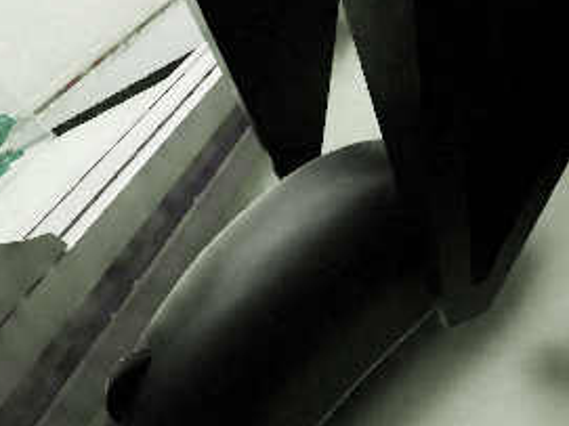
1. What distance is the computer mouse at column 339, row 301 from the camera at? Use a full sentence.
The computer mouse at column 339, row 301 lies at roughly 4.0 inches from the camera.
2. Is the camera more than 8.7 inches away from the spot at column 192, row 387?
no
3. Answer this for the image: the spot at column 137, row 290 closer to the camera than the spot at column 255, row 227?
no
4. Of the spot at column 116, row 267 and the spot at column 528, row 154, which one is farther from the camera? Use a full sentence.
Looking at the spot at column 528, row 154 and the spot at column 116, row 267, the one further back is the spot at column 116, row 267.
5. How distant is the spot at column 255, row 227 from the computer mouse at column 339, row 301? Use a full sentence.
The segment joining the computer mouse at column 339, row 301 and the spot at column 255, row 227 has a length of 1.2 inches.
